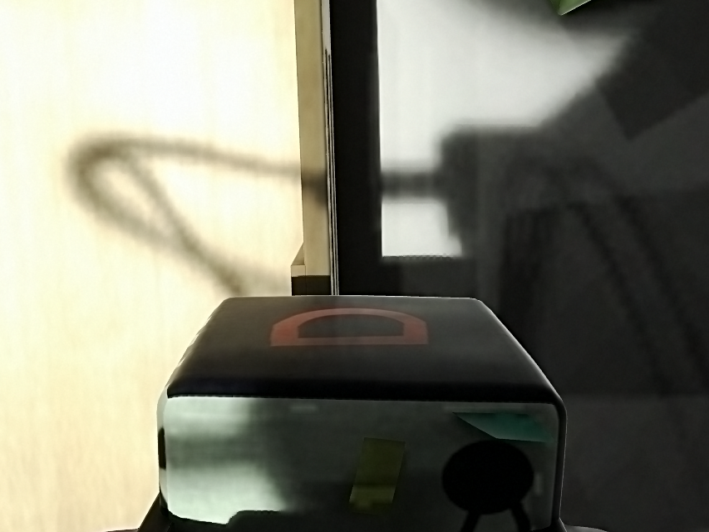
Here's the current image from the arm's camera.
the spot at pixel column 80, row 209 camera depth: 29 cm
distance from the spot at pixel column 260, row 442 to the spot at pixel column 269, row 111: 17 cm
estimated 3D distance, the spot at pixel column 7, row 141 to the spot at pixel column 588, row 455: 28 cm
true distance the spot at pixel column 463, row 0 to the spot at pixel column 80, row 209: 18 cm
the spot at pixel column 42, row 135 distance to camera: 28 cm
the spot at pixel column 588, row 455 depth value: 31 cm
